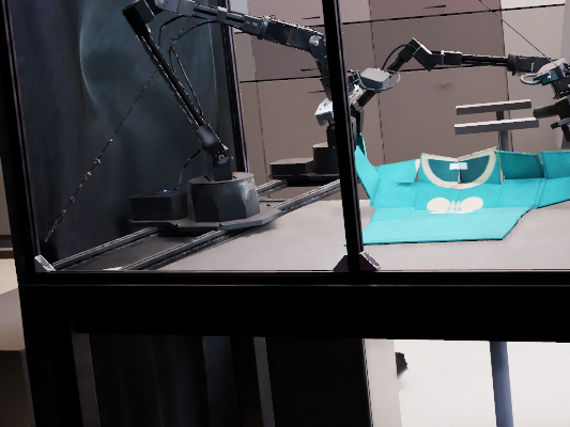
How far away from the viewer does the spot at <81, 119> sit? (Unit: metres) 2.68
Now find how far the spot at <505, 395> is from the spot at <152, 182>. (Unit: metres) 0.98
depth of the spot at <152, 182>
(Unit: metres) 2.99
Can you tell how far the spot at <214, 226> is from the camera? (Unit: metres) 2.73
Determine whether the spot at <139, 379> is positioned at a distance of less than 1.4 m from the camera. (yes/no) No
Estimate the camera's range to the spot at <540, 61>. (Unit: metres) 3.20
